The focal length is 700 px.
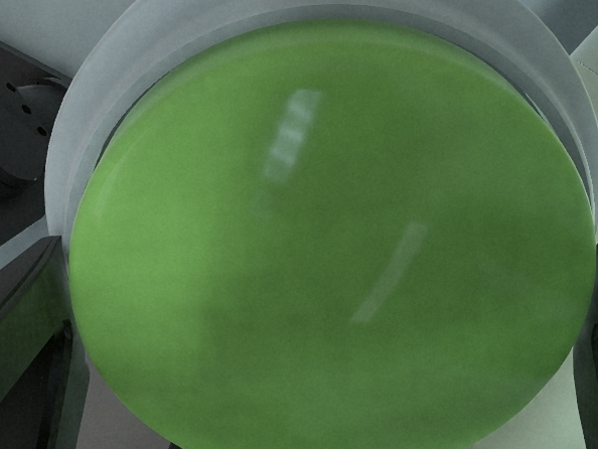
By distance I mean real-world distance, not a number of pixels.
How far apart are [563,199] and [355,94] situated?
0.029 meters

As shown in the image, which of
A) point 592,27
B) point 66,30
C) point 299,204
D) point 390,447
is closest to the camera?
point 299,204

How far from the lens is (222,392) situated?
9.3cm

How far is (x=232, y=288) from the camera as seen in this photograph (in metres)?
0.084

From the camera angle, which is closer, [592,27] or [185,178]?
[185,178]

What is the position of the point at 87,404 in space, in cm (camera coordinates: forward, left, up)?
(143.8, 43.4, -36.8)

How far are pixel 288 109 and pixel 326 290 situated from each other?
0.071 ft

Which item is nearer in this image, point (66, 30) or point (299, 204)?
point (299, 204)

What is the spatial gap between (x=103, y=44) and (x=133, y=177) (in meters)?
0.024

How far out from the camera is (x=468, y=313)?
87mm

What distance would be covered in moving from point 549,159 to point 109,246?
5.3cm

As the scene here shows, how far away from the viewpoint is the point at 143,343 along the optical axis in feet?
0.298

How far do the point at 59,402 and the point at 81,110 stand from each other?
0.131ft

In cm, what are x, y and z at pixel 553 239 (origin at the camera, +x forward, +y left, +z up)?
(8.6, -3.1, -0.2)

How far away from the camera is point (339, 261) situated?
0.082 meters

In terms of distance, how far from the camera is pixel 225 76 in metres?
0.077

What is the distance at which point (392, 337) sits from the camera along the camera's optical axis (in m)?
0.087

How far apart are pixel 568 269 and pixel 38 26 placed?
0.407m

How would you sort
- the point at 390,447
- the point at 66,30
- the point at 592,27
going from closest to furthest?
the point at 390,447
the point at 592,27
the point at 66,30

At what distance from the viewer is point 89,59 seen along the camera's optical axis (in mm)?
95

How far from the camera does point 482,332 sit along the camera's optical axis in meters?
0.089

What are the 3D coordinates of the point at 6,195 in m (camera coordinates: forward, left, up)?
(0.314, 0.131, 0.013)
